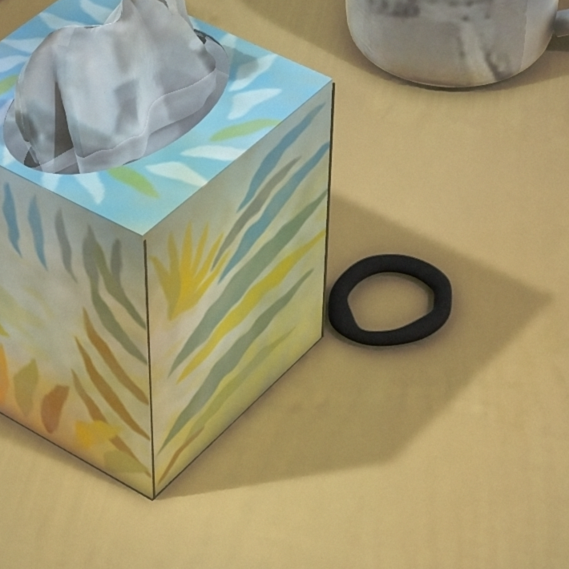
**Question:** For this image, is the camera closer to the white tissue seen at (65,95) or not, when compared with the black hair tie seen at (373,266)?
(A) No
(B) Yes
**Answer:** B

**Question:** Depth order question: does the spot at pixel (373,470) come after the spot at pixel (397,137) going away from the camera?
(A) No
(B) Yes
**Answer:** A

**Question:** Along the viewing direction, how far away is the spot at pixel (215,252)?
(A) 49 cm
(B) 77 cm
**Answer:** B

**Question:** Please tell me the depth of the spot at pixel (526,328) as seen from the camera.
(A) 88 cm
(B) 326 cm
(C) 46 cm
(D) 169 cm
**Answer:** A

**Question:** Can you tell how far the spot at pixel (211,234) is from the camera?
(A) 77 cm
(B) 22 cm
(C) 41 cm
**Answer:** A

